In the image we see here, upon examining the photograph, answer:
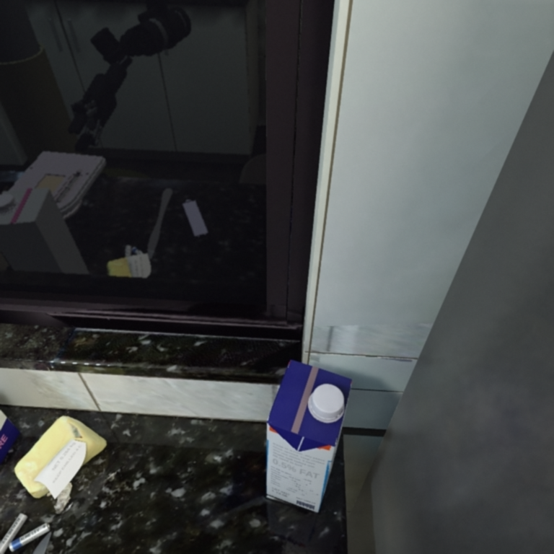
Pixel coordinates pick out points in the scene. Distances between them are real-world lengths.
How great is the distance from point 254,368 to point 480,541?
318 millimetres

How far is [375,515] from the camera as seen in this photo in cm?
60.6

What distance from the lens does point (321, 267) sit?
1.347 ft

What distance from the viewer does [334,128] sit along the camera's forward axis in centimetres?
31.1

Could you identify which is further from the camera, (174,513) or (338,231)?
(174,513)

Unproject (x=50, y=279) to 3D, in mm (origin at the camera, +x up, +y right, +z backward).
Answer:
(-3, -287, -558)

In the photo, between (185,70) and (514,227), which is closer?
(514,227)

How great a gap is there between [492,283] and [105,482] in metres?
0.544

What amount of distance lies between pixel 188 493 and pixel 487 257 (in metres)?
0.482

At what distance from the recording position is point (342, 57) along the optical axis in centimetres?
27.6

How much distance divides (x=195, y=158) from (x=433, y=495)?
370mm

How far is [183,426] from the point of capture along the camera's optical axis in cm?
64.0

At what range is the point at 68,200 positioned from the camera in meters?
0.462

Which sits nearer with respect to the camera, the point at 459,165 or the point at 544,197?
the point at 544,197

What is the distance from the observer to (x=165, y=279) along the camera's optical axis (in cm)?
54.4

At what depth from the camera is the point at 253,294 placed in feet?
1.821

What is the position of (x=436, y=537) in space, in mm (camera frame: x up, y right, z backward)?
(-218, 133, -368)
